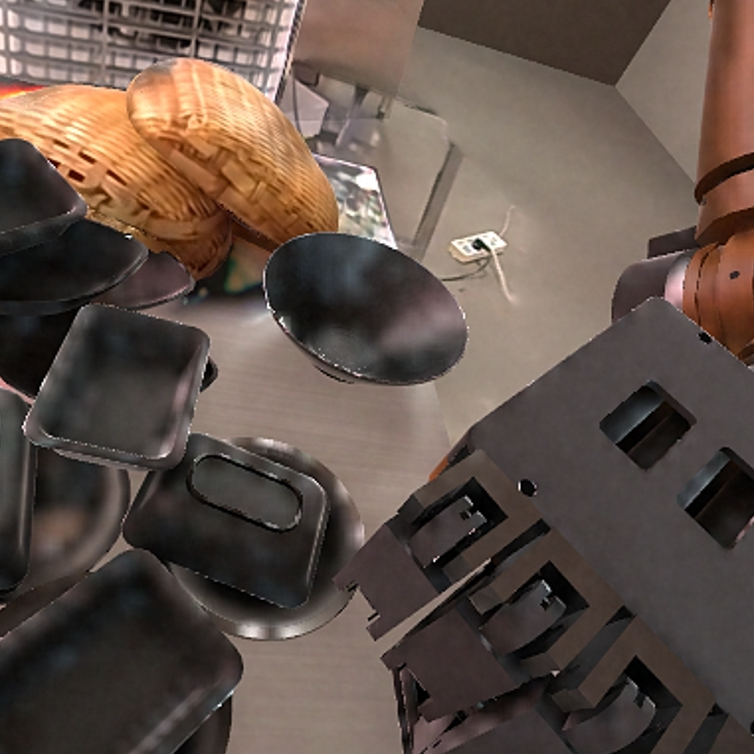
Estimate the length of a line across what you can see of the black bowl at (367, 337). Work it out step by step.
Actual span ≈ 13.5 cm
Edge pixels: (265, 298), (466, 323)
Span in the image = sqrt((466 - 265)^2 + (323 - 298)^2) = 203 px
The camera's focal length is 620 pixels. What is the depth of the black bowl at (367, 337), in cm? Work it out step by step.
Distance = focal length * actual span / span in the image = 620 * 13.5 / 203 = 41.2 cm
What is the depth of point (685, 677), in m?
0.15
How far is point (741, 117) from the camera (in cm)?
35.0
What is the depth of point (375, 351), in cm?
42.5
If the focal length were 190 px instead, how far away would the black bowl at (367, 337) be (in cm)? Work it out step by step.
Distance = focal length * actual span / span in the image = 190 * 13.5 / 203 = 12.6 cm
